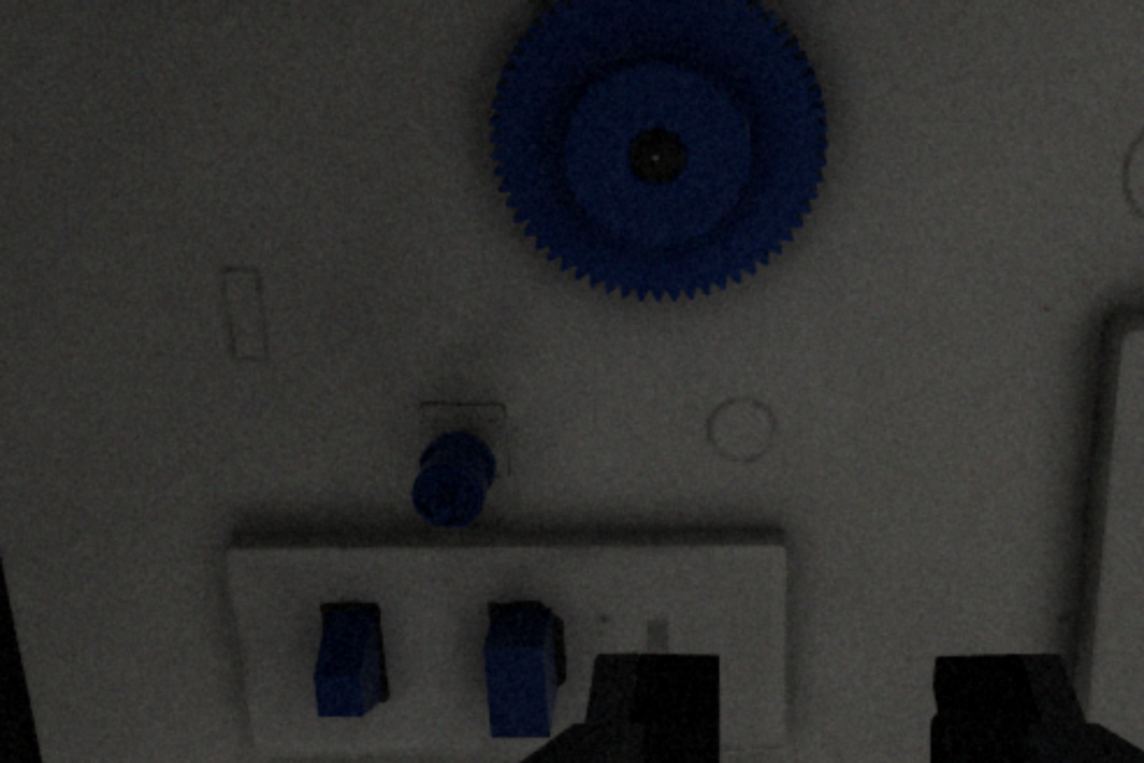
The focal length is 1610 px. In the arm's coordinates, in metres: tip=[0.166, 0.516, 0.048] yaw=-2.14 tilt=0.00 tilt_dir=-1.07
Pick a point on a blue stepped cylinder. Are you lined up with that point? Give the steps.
Blue stepped cylinder: pixel (455, 488)
Going straight down, the gripper lands at: (789, 325)
Offset right in the picture ~ -0.065 m
Offset up in the picture ~ -0.023 m
Picture right, in the arm's axes = (cos(yaw), sin(yaw)) = (cos(-2.14), sin(-2.14)) = (-0.539, -0.842)
Picture up, in the arm's axes = (-sin(yaw), cos(yaw)) = (0.842, -0.539)
Move = offset right * picture right + offset up * picture up = -0.065 * (-0.539, -0.842) + (-0.023) * (0.842, -0.539) = (0.016, 0.067) m
Goal = tip + move = (0.166, 0.516) + (0.016, 0.067) = (0.182, 0.583) m
Distance to move = sqrt(0.016**2 + 0.067**2) = 0.069 m
Lined up (within 0.02 m)? 0.069 >= 0.02, so no
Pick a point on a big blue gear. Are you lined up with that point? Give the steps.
Big blue gear: pixel (671, 82)
Going straight down, the gripper lands at: (789, 325)
Offset right in the picture ~ -0.023 m
Offset up in the picture ~ 0.052 m
Picture right, in the arm's axes = (cos(yaw), sin(yaw)) = (cos(-2.14), sin(-2.14)) = (-0.539, -0.842)
Picture up, in the arm's axes = (-sin(yaw), cos(yaw)) = (0.842, -0.539)
Move = offset right * picture right + offset up * picture up = -0.023 * (-0.539, -0.842) + 0.052 * (0.842, -0.539) = (0.056, -0.009) m
Goal = tip + move = (0.166, 0.516) + (0.056, -0.009) = (0.222, 0.507) m
Distance to move = sqrt(0.056**2 + (-0.009)**2) = 0.057 m
Lined up (within 0.02 m)? 0.057 >= 0.02, so no
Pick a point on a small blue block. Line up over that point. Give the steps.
Small blue block: pixel (349, 659)
Going straight down, the gripper lands at: (789, 325)
Offset right in the picture ~ -0.089 m
Offset up in the picture ~ -0.064 m
Picture right, in the arm's axes = (cos(yaw), sin(yaw)) = (cos(-2.14), sin(-2.14)) = (-0.539, -0.842)
Picture up, in the arm's axes = (-sin(yaw), cos(yaw)) = (0.842, -0.539)
Move = offset right * picture right + offset up * picture up = -0.089 * (-0.539, -0.842) + (-0.064) * (0.842, -0.539) = (-0.006, 0.109) m
Goal = tip + move = (0.166, 0.516) + (-0.006, 0.109) = (0.160, 0.625) m
Distance to move = sqrt((-0.006)**2 + 0.109**2) = 0.109 m
Lined up already (within 0.02 m)? 0.109 >= 0.02, so no
